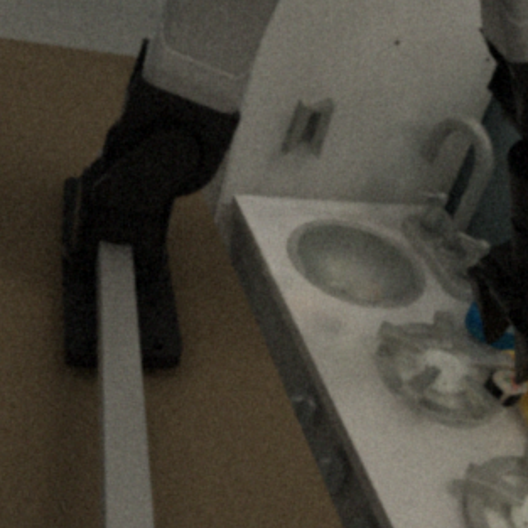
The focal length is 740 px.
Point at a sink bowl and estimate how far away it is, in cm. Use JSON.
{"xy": [385, 279], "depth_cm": 86.5}
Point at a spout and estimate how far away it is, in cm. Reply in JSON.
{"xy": [469, 122], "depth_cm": 80.0}
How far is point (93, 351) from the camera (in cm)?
43.1
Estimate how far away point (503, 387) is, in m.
0.653
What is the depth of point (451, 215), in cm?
97.0
